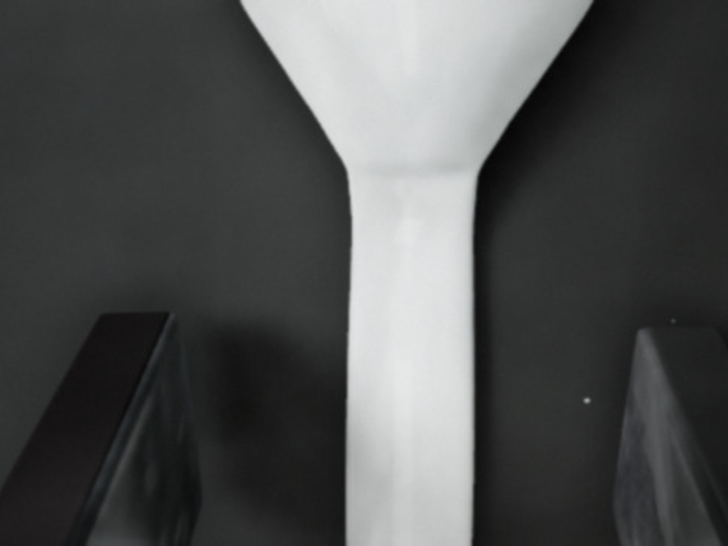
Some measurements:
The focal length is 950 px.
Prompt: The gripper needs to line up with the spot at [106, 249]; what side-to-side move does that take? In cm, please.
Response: left by 2.8

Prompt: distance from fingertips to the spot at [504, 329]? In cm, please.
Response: 1.2

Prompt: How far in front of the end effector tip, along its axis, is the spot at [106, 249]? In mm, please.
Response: 6

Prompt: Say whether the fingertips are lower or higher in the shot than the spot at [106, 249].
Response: lower

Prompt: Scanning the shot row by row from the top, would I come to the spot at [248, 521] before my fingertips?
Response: no

